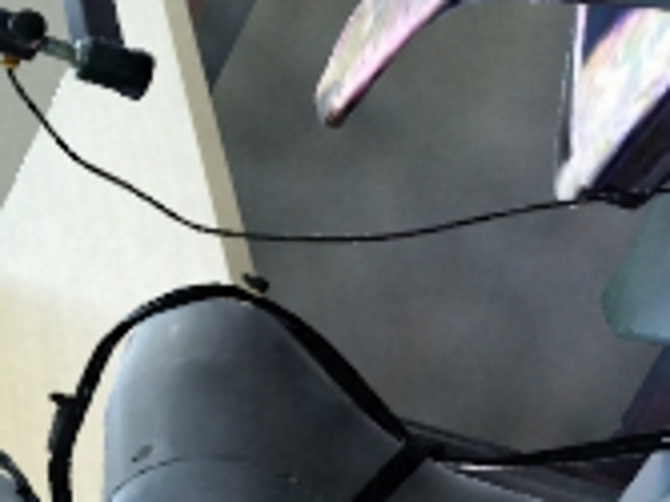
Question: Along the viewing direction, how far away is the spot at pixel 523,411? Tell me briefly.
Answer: Its depth is about 13.2 ft.

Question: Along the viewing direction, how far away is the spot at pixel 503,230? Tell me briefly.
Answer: Its depth is about 12.8 ft.

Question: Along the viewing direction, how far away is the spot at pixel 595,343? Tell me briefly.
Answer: Its depth is about 13.1 ft.

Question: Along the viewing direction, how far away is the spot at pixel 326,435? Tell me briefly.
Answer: Its depth is about 6.1 ft.

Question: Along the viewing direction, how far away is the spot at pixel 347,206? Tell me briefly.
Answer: Its depth is about 12.6 ft.

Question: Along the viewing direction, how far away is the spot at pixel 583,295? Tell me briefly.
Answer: Its depth is about 13.0 ft.

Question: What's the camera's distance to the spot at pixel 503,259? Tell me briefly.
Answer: 12.8 ft.

